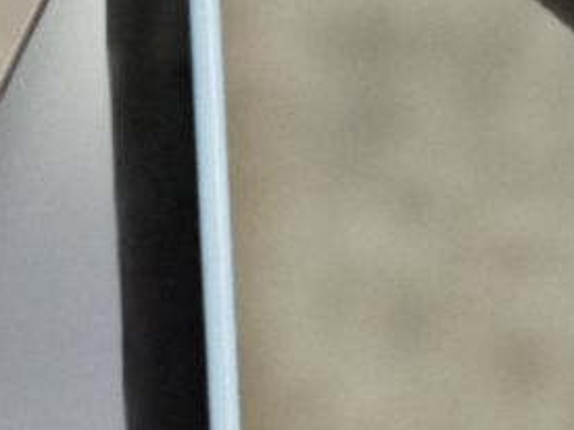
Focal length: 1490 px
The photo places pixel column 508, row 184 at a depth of 5 in.
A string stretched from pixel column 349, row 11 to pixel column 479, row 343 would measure 1 in.
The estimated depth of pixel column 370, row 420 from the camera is 5 in.
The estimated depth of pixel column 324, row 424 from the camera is 5 in.
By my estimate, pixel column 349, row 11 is 5 in from the camera.
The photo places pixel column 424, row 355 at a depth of 5 in.
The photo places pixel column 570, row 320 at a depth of 5 in.
